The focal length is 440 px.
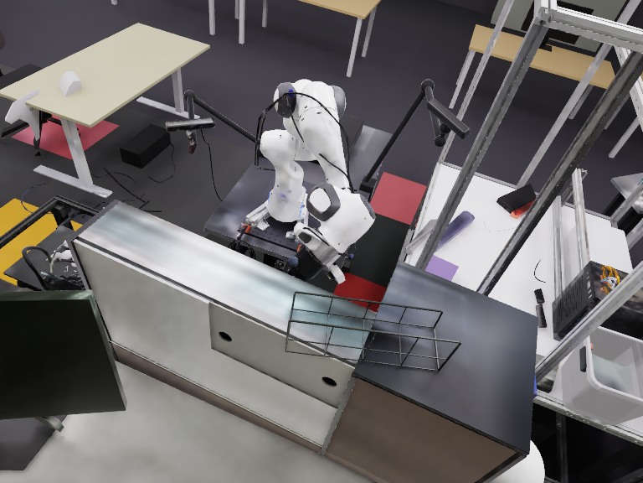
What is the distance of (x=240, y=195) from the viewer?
2.00 meters

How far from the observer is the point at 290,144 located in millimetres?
1584

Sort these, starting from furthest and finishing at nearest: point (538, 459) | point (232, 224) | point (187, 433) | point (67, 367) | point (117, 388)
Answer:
point (232, 224)
point (538, 459)
point (187, 433)
point (117, 388)
point (67, 367)

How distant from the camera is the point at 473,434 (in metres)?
0.71

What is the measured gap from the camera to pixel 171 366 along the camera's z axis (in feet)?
3.48

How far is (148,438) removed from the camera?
1.00 m

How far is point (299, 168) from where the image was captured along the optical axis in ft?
5.61

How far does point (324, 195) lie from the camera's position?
1.06 meters

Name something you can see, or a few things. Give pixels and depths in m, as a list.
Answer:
- grey flat bar (427, 229): 2.508 m

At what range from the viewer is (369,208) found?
3.408ft

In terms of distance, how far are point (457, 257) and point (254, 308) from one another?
1872mm

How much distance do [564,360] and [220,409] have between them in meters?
1.73

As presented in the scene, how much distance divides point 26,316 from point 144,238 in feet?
0.78

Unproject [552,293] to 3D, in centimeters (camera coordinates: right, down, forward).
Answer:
(125.3, 28.3, 235.5)

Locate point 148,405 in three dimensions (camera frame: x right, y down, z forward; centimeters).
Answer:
(-41.8, 39.6, 105.2)

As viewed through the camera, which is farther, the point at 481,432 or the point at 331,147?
the point at 331,147

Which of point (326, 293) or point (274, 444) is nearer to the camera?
point (326, 293)

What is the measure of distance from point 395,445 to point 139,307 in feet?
1.94
